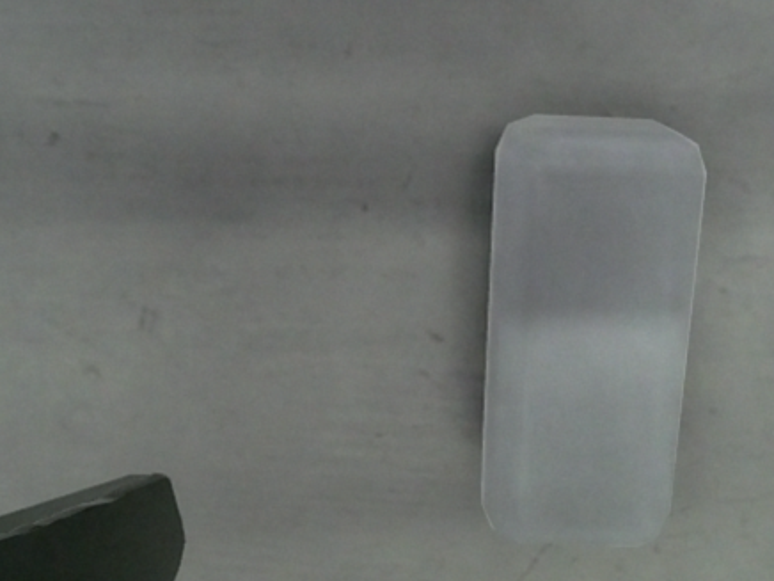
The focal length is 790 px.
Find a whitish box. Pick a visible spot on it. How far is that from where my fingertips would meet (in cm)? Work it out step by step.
Where the fingertips would meet: pixel (492, 464), depth ≈ 9.9 cm
Whitish box: pixel (629, 301), depth ≈ 14.9 cm
Ahead = object depth − fingertip depth = 14.9 − 9.9 = 5.0 cm
Right of the fingertips ≈ 2.6 cm
Down from the fingertips ≈ -1.5 cm
Straight-line distance = √(ahead² + right² + down²) = √(5.0² + 2.6² + (-1.5)²) = 5.8 cm
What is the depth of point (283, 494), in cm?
19.6
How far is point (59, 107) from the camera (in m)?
0.173
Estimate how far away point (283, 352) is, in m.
0.187
